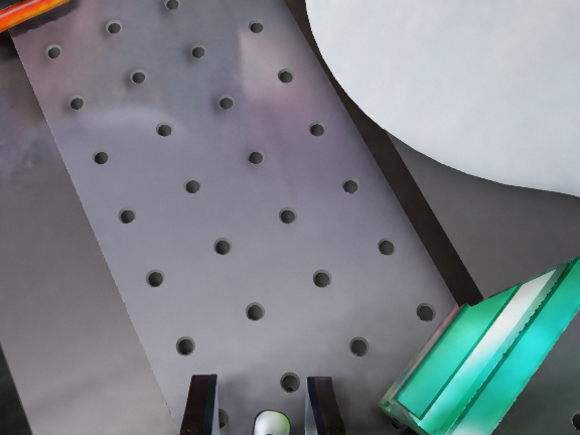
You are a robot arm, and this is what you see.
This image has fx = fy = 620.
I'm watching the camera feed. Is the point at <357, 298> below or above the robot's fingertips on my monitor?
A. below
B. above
B
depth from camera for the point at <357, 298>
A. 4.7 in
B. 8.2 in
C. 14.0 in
B
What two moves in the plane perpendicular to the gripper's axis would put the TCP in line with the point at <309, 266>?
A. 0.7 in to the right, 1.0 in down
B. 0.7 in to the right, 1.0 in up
B
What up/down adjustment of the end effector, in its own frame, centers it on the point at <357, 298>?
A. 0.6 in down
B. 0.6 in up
B
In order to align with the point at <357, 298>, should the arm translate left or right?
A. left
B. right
B
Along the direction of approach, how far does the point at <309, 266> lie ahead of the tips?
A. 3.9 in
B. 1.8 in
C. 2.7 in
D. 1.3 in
B
